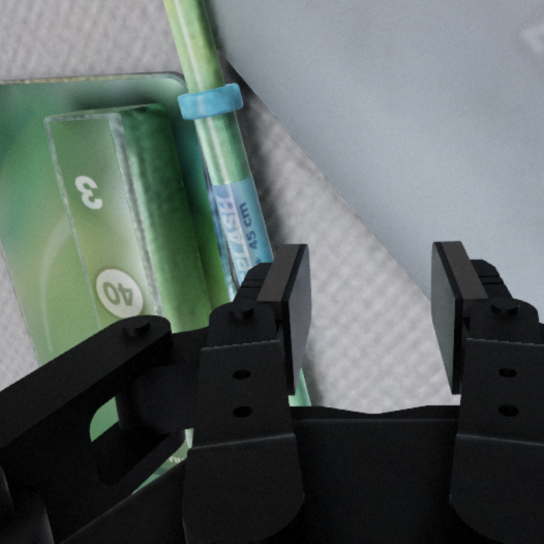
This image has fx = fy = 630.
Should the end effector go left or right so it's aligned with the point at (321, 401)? left
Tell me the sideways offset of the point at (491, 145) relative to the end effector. 5.0 cm right
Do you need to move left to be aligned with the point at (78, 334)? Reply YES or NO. YES
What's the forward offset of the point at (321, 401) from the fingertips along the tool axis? 16.7 cm
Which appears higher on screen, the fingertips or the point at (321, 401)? the fingertips
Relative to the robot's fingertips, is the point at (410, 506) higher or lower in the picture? lower
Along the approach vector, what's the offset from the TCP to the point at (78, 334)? 23.4 cm
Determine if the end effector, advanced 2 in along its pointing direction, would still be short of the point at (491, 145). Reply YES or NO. YES
